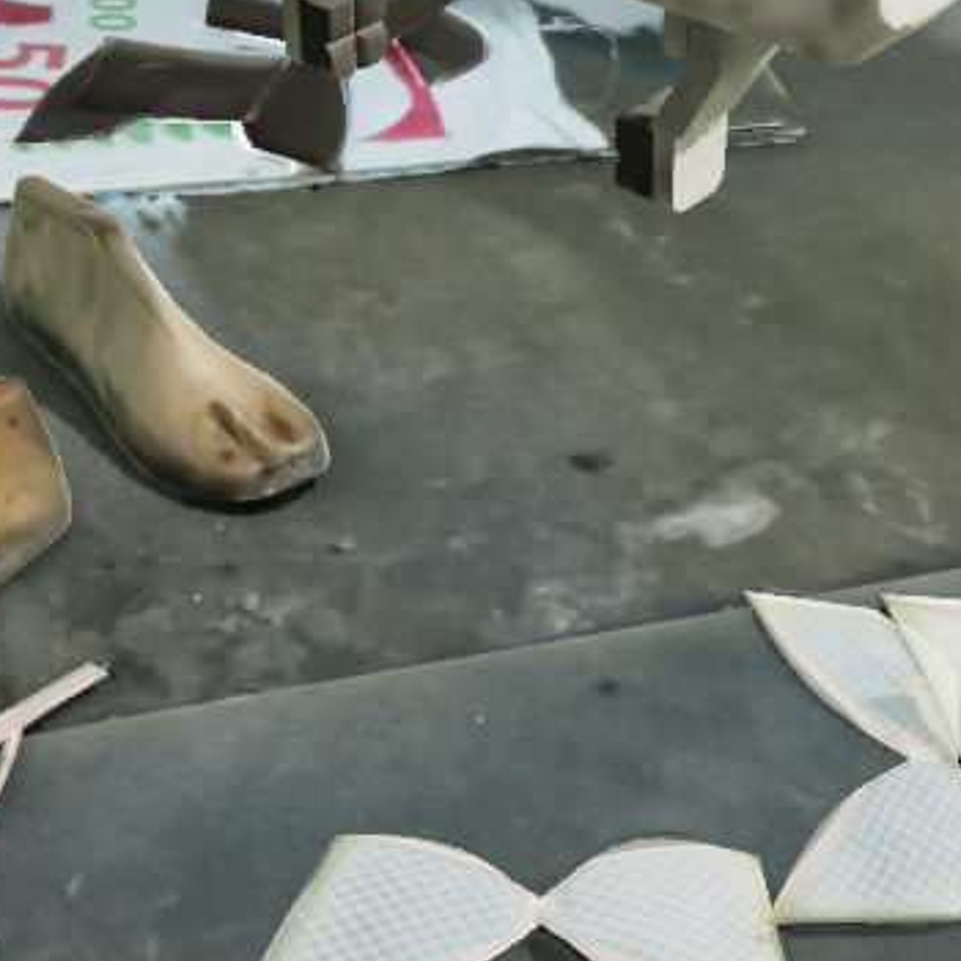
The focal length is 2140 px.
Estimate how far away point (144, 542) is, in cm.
105.2
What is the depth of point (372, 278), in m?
1.260
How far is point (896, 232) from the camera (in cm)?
132.5
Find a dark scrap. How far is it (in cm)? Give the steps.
Position in the image: (177, 89)
Opposite edges: (87, 72), (268, 92)
Apparent span = √((268 - 87)² + (92 - 72)²) = 182 px
Real span ≈ 12.5 cm
Distance from the camera = focal length × real span / apparent span = 2140 × 12.5 / 182 = 147.0 cm
